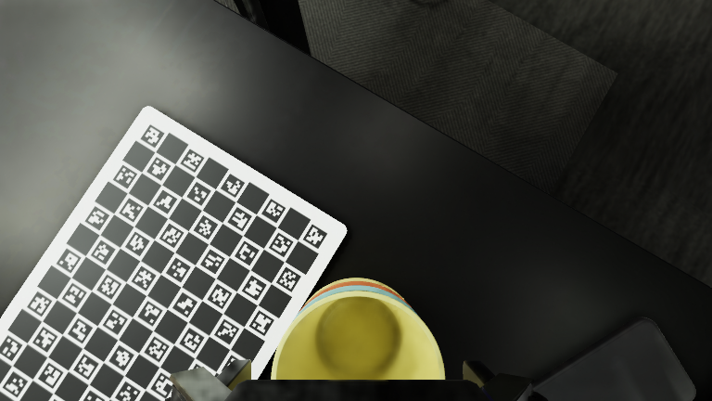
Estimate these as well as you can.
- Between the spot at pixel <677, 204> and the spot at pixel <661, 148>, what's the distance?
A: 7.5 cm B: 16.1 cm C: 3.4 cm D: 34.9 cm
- B
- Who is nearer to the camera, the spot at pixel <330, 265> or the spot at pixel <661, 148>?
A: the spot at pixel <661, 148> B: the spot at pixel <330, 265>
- B
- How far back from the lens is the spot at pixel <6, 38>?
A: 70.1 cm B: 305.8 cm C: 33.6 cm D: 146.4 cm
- C
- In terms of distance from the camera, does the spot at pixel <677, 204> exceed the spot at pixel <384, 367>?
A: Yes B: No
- A
